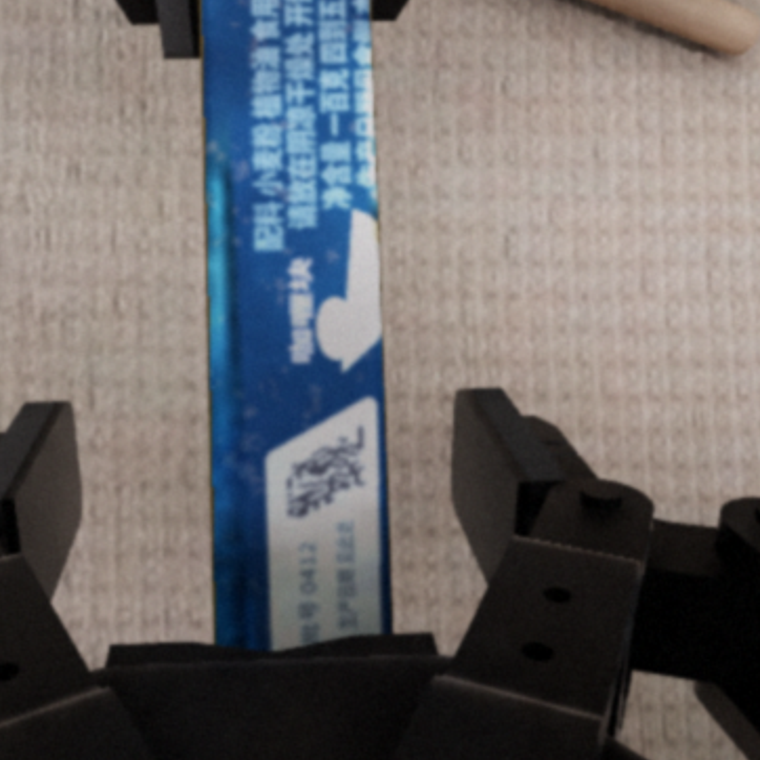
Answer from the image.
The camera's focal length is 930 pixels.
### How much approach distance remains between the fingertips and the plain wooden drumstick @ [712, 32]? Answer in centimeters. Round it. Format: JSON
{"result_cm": 19}

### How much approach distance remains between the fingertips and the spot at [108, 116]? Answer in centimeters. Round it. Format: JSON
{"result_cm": 19}

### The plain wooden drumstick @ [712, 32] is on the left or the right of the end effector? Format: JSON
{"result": "right"}

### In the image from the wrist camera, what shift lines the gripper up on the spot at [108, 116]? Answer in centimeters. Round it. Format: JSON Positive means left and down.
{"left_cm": 5, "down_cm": -4}

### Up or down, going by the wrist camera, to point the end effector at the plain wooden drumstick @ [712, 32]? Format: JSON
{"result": "up"}

